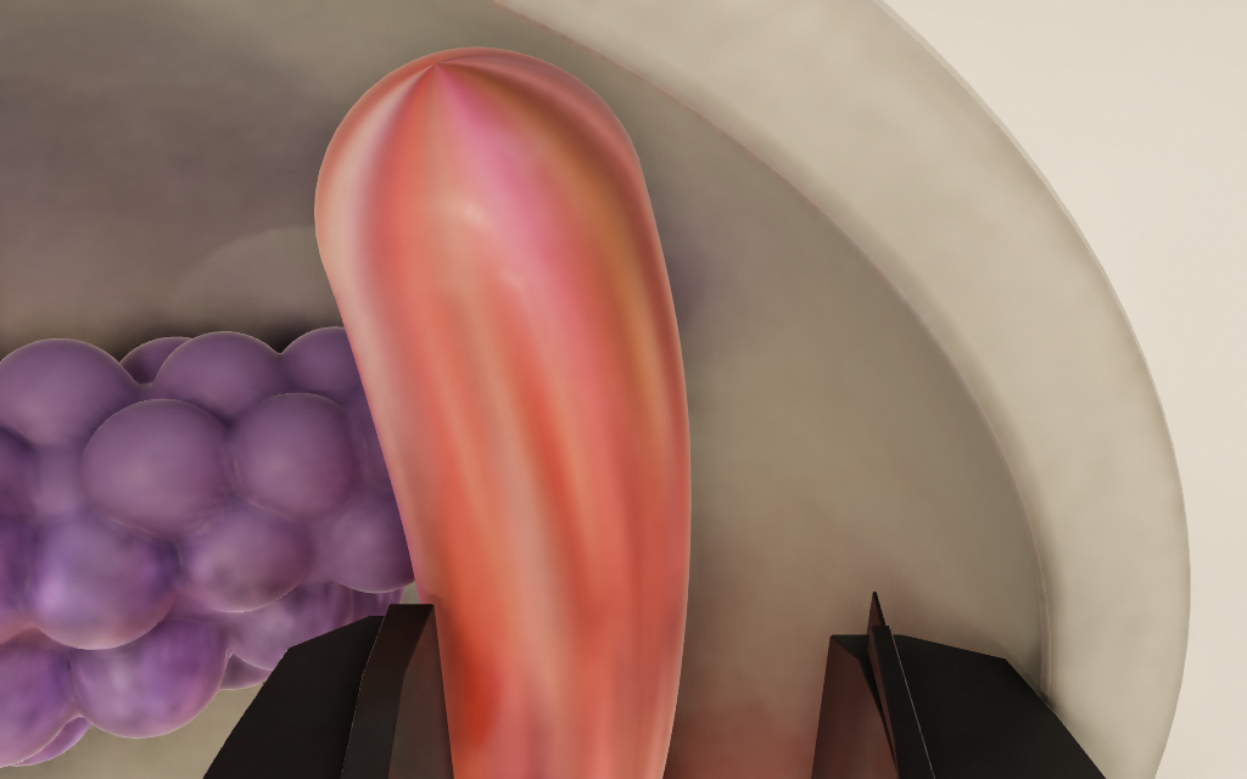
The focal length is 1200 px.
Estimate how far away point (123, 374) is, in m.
0.123
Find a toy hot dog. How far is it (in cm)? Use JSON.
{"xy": [509, 153], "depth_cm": 8.0}
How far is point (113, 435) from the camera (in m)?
0.112
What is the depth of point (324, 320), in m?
0.143
